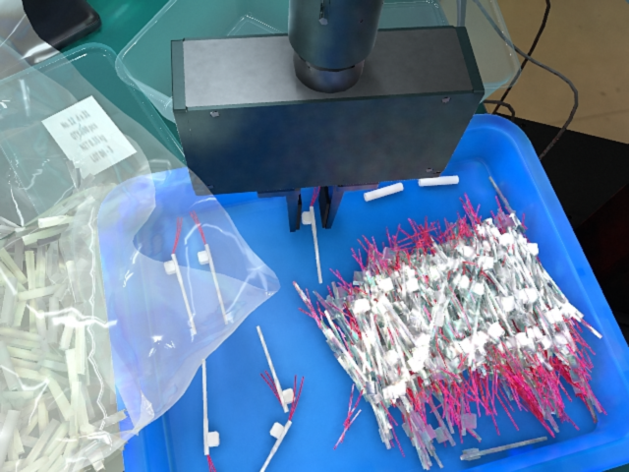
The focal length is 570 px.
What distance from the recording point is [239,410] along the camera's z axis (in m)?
0.376

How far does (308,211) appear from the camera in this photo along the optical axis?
17.02 inches

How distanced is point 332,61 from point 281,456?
24.9 cm

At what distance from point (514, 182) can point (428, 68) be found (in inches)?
7.52

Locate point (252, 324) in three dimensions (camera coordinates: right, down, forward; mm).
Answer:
(-44, 62, 401)

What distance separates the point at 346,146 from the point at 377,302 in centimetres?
11.7

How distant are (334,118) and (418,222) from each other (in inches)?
7.09

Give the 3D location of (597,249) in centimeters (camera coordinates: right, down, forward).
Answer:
(42.8, 2.0, 86.7)

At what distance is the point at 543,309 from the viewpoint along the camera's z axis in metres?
0.377

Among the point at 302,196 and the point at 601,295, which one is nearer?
the point at 601,295

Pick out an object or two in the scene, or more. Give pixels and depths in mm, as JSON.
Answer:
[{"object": "loose white tube", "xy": [377, 194], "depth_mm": 443}]

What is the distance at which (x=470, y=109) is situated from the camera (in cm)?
29.1

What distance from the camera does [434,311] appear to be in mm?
366

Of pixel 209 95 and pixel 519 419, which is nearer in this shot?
pixel 209 95

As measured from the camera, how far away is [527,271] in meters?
0.390

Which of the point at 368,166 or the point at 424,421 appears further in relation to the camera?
the point at 424,421

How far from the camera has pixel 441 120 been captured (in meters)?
0.297

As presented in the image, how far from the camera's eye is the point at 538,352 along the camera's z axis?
1.204 feet
